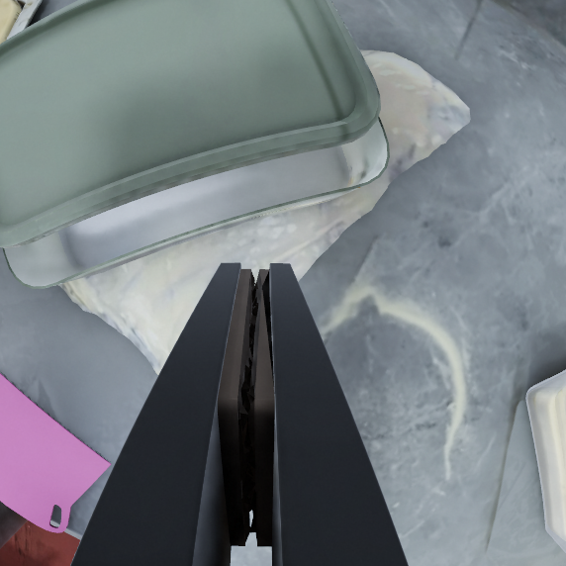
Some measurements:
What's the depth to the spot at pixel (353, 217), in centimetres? 27.1 centimetres
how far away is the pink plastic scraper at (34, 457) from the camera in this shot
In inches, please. 9.7 inches
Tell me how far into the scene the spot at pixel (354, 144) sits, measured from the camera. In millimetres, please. 234 millimetres
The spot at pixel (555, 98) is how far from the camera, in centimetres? 29.0 centimetres
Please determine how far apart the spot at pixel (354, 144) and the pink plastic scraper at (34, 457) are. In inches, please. 12.5 inches
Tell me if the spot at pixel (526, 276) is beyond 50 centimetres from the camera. nope
